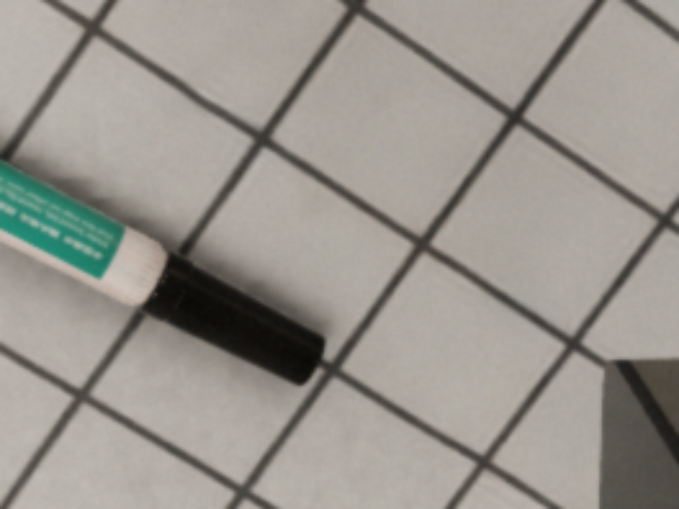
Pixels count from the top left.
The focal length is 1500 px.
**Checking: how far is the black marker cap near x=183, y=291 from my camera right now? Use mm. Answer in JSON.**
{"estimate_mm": 347}

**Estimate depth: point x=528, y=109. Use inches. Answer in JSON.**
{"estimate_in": 14.3}

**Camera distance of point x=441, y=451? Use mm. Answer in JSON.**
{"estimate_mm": 386}

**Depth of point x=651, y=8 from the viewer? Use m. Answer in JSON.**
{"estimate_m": 0.360}

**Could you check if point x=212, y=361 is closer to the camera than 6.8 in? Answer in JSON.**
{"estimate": false}

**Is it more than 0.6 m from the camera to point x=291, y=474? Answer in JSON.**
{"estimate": false}

